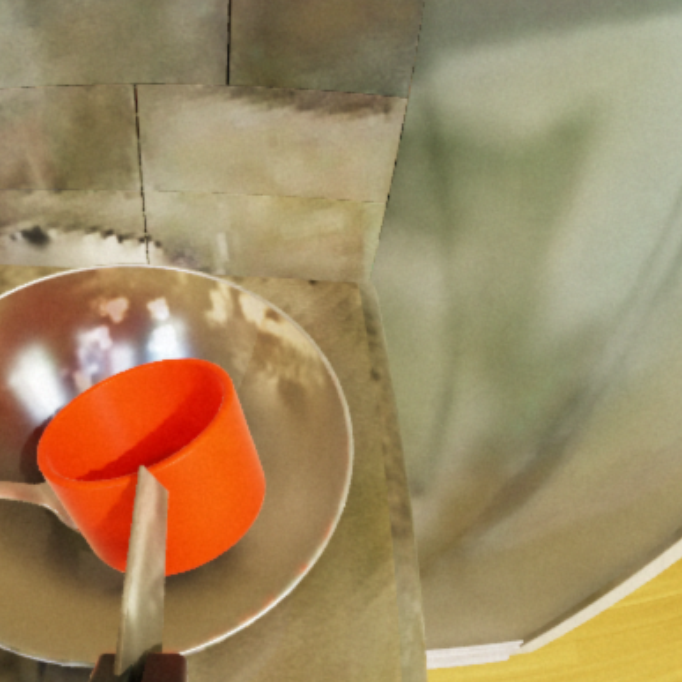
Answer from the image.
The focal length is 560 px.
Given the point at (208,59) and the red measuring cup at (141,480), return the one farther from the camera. the point at (208,59)
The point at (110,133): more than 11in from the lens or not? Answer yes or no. no
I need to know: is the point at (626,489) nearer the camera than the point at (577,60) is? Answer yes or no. no
